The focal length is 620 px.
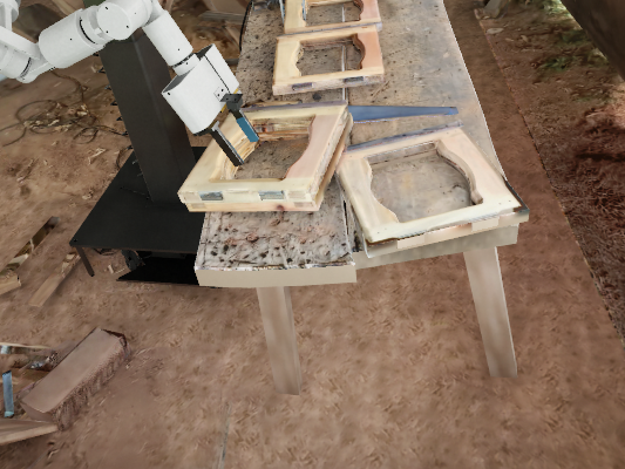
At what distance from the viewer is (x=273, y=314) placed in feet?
5.13

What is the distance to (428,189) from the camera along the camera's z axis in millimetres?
1240

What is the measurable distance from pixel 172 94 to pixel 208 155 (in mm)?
298

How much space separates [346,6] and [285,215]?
1.04 m

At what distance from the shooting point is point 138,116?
185.5cm

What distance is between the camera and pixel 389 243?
43.33 inches

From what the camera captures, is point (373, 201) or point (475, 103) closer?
point (373, 201)

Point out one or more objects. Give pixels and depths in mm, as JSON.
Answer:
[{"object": "brown wood block", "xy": [88, 376], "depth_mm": 1830}, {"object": "hand saw", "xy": [398, 111], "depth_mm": 1464}]

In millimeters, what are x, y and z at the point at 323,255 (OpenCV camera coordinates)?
(19, 38, 1134)

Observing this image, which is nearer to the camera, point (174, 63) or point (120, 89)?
point (174, 63)

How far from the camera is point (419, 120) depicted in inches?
56.42

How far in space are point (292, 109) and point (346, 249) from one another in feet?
1.31

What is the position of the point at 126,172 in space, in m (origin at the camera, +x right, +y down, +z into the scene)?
(-0.692, -0.228, 2.268)

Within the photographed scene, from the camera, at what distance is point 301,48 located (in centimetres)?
175.7

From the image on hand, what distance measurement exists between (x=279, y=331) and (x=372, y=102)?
626 millimetres

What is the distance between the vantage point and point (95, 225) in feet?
6.73

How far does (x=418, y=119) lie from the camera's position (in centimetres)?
143.7

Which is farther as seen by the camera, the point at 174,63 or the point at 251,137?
the point at 251,137
